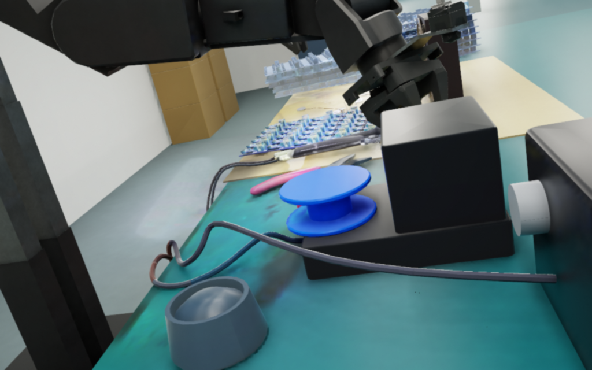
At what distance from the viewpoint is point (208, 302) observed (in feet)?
1.048

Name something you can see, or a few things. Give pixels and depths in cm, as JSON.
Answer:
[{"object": "soldering iron cord", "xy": [151, 273], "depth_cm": 44.0}, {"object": "blue circuit board panel", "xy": [296, 133], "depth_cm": 76.1}, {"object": "round grey container", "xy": [208, 314], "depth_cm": 31.2}]

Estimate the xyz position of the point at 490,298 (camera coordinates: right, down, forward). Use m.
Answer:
(0.114, 0.066, 0.316)

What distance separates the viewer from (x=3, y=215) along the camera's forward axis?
0.944 metres

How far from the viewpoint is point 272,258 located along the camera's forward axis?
1.405 ft

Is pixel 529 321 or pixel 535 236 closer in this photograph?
pixel 529 321

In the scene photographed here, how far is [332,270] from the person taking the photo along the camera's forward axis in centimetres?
37.6

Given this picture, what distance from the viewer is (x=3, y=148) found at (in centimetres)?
100.4

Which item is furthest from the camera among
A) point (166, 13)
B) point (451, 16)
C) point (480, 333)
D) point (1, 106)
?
point (1, 106)

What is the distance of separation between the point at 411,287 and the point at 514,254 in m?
0.073

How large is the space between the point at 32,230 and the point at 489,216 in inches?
35.00

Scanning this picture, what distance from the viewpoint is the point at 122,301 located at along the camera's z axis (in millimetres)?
2056

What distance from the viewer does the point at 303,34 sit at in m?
0.613

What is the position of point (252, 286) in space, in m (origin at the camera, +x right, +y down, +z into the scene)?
(-0.031, 0.074, 0.393)

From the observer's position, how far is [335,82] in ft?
3.764

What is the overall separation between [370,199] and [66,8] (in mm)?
421

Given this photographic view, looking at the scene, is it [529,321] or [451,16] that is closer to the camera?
[529,321]

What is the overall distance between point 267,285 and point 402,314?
10.9 centimetres
